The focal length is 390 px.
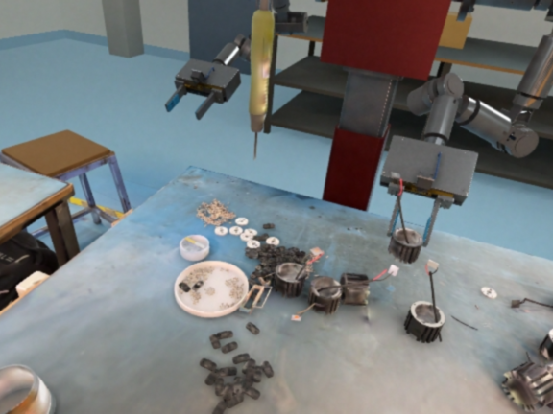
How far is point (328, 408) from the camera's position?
48.5 cm

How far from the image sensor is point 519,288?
0.701m

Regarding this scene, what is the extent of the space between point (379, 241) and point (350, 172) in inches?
14.13

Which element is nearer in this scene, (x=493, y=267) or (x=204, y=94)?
(x=493, y=267)

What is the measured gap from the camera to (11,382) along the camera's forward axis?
17.86 inches

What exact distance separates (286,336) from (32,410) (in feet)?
1.050

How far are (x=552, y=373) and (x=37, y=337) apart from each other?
70.9 centimetres

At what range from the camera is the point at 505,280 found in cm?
71.7

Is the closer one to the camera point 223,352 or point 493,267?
point 223,352

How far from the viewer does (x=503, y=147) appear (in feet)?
2.860

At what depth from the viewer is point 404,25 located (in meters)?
0.860

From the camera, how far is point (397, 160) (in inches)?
26.94

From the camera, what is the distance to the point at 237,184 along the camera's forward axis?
922 mm

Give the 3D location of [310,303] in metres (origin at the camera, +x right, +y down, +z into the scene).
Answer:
(0.054, 0.153, 0.615)

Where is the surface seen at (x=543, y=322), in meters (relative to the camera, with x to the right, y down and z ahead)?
(0.438, 0.189, 0.638)

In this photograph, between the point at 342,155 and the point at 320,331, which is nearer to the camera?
the point at 320,331

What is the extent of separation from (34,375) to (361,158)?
87.6 cm
